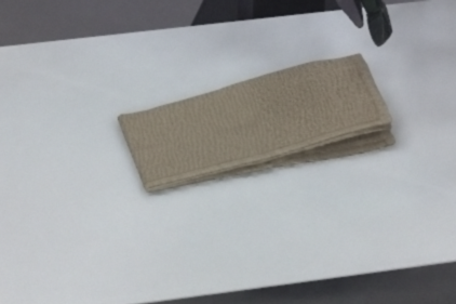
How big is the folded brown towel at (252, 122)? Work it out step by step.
True size ~ 39.7 cm
Edges: (127, 145), (383, 99)
Size in pixels = sqrt((383 - 127)**2 + (145 - 99)**2) = 260 px
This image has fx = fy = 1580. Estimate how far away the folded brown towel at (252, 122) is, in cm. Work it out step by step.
Depth = focal length * true size / size in pixels = 1580 * 39.7 / 260 = 241.3 cm
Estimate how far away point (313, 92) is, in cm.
242.3
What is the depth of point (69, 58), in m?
2.539
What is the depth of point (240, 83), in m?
2.447
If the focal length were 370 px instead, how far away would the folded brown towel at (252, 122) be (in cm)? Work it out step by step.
Depth = focal length * true size / size in pixels = 370 * 39.7 / 260 = 56.5 cm
